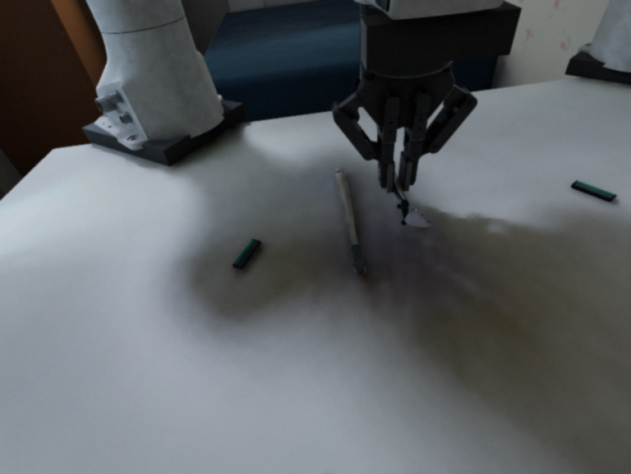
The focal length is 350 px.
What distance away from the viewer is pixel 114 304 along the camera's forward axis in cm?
32.4

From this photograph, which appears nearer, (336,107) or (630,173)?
(336,107)

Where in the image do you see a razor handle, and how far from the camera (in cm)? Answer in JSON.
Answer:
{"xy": [413, 220], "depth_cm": 32.8}

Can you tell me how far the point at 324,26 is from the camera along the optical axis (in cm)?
185.5

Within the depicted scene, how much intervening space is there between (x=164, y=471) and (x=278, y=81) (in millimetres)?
1397

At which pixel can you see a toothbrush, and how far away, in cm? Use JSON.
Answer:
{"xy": [350, 221], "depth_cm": 36.4}

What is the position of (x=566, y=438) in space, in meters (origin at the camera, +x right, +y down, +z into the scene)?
(0.150, 0.120, 0.210)

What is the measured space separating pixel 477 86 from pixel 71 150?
1480 mm

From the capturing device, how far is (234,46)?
1736 millimetres

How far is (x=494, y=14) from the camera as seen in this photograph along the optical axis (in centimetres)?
20.6

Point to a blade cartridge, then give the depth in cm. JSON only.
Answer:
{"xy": [600, 193], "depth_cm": 36.3}

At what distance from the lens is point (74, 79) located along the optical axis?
5.114 feet

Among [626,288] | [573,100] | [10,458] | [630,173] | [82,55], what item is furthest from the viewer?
[82,55]

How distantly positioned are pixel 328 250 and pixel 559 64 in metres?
1.261

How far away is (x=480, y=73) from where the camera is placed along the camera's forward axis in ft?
4.718

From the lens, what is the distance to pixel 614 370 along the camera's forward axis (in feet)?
0.776

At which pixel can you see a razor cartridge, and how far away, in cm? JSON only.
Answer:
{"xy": [243, 256], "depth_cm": 34.7}

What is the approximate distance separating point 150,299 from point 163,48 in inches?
12.98

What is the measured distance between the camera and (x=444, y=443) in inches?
8.46

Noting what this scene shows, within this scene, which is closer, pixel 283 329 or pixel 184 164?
pixel 283 329

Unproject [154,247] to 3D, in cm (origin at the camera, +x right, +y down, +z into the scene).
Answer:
(-17.3, 1.1, 37.8)
